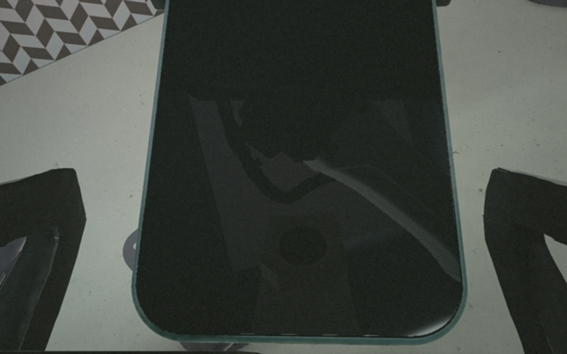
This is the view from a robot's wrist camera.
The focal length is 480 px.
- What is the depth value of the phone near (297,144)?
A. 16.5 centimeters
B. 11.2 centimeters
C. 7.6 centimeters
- B.
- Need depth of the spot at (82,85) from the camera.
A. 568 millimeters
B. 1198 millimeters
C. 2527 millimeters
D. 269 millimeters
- A.
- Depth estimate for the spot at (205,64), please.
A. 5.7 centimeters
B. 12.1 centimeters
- B.
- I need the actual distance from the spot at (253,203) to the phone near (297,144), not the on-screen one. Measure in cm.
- 1.7 centimeters
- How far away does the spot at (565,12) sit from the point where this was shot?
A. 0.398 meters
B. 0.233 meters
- A.
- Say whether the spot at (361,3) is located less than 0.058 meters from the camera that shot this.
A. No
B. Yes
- A.
